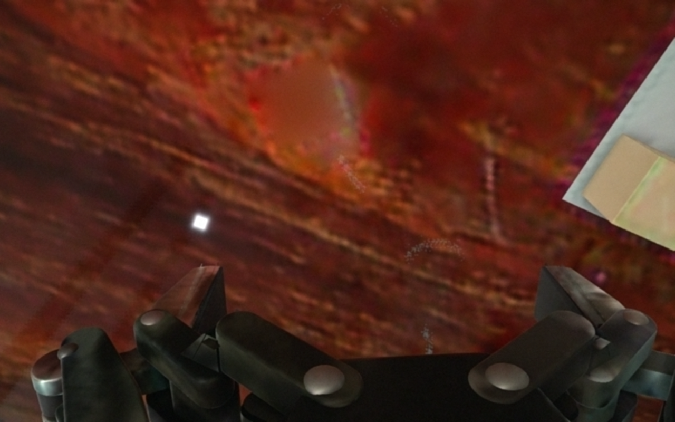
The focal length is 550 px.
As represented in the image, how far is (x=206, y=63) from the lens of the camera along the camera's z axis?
8.42 inches

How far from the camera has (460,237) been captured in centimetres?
24.4

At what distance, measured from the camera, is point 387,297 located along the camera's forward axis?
0.846 ft

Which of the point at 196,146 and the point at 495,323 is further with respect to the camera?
the point at 495,323

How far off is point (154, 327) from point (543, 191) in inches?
6.81

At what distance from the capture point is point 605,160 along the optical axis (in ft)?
0.743

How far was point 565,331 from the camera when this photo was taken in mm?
110

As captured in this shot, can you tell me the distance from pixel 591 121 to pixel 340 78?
104 millimetres

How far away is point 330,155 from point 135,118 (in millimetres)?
81

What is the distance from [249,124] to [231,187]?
0.029 m

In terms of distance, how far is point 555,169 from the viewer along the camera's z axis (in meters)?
0.231

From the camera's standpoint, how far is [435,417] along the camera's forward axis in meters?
0.088

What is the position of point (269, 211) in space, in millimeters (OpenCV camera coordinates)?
(-30, 0, 240)

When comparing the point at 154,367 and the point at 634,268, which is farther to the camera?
the point at 634,268

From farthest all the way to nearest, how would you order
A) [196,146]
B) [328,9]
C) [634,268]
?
[634,268] → [196,146] → [328,9]

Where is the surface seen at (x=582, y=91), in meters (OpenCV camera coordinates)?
(0.098, -0.048, 0.217)

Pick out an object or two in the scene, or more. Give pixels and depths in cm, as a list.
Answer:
- wooden block (643, 191): 20.2 cm

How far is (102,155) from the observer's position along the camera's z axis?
23.0cm
